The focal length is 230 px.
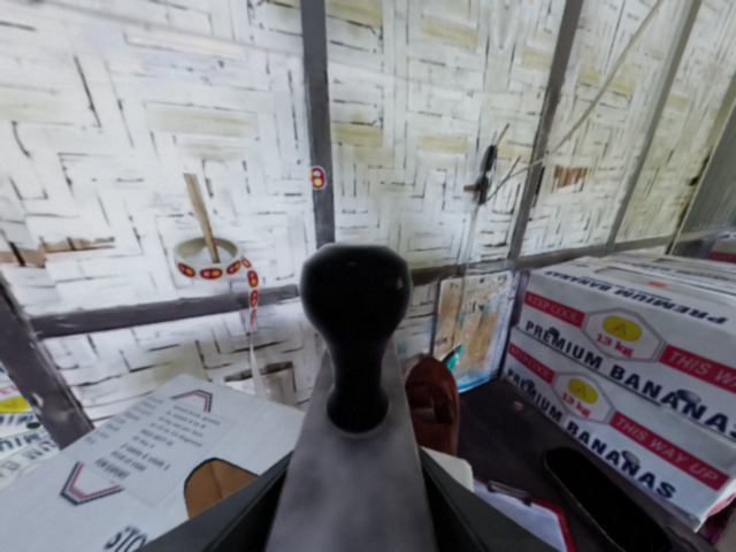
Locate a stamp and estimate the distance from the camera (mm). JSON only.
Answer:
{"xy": [332, 489], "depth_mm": 61}

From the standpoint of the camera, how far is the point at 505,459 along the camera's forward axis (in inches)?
26.34

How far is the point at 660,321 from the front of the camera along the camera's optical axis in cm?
52.6

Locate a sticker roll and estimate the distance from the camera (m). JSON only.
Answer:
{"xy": [227, 267], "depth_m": 0.397}

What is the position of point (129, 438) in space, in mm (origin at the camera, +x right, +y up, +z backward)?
(-220, -150, -211)

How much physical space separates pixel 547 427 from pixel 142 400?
1.05 metres

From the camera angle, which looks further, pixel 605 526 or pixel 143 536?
pixel 605 526

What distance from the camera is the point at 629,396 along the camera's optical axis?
1.956 ft

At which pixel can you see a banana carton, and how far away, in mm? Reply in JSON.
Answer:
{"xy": [614, 413], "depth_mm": 622}

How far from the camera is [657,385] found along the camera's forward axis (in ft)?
1.79

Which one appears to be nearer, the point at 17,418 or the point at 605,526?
the point at 605,526

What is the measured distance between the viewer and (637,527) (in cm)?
50.9

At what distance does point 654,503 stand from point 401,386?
0.98 metres

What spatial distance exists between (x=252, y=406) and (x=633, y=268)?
1.11 m

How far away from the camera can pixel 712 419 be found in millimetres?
483

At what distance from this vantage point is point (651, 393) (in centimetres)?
55.7

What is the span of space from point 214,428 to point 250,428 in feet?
0.11

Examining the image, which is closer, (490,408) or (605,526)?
(605,526)

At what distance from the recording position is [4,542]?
14.7 centimetres

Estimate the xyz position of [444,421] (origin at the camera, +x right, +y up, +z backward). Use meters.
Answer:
(0.208, -0.396, -0.622)
